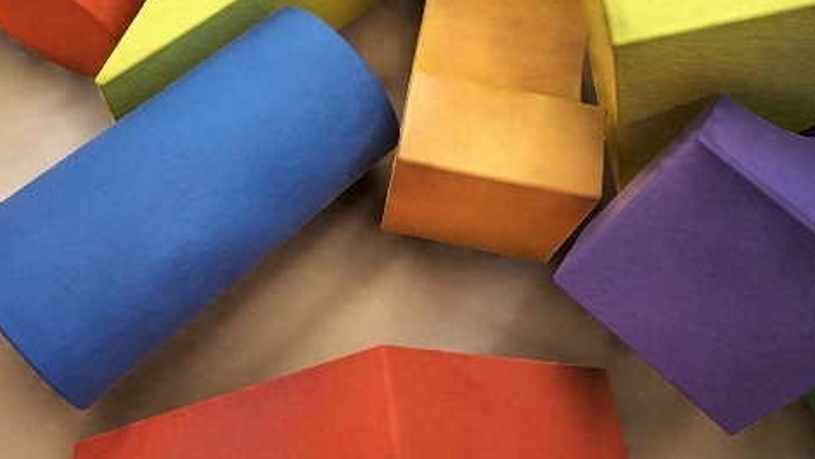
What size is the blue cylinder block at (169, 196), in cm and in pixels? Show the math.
True size ~ 7.5 cm
Edges: (3, 335), (351, 45)
Size in pixels = sqrt((351 - 3)**2 + (335 - 45)**2) = 453 px
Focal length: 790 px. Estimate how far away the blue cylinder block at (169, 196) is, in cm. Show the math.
Distance from the camera = focal length * true size / size in pixels = 790 * 7.5 / 453 = 13.1 cm
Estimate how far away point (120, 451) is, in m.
0.14
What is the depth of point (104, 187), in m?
0.13
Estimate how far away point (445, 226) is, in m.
0.16
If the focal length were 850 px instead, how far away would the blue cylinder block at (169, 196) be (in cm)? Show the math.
Distance from the camera = focal length * true size / size in pixels = 850 * 7.5 / 453 = 14.1 cm
